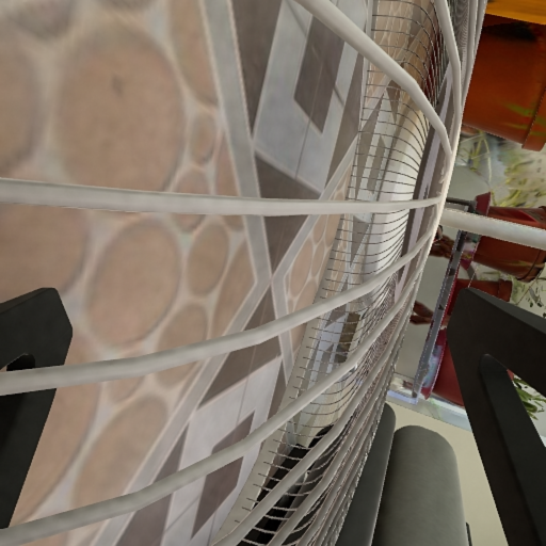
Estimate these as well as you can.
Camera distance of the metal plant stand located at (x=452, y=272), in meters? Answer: 0.989
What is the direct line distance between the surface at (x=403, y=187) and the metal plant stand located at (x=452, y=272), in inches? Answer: 18.5
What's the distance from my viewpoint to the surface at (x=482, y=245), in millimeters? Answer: 972
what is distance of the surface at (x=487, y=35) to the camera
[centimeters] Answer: 72.3
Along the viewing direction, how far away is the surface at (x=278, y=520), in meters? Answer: 0.443
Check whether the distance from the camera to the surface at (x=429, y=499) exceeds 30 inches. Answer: No.
